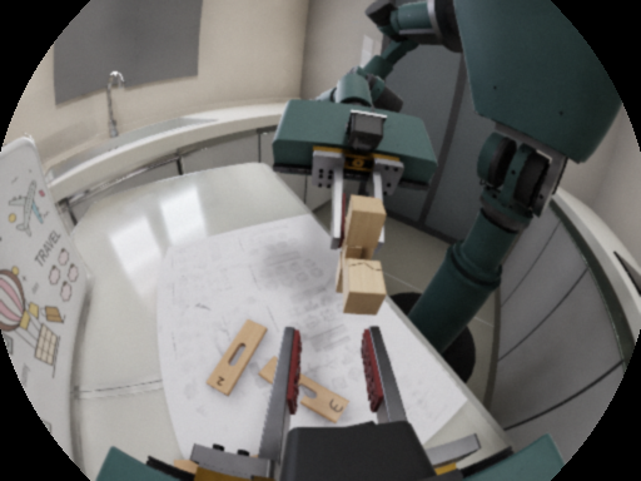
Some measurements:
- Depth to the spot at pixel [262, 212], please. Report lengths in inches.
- 18.2 in
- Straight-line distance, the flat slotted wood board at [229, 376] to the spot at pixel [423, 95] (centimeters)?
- 179.4 cm
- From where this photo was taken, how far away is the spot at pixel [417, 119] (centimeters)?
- 21.0 cm
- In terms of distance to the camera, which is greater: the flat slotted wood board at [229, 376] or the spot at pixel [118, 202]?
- the spot at pixel [118, 202]
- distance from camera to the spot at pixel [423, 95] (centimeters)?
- 128.2 cm
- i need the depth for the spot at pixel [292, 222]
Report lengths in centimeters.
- 43.4 cm
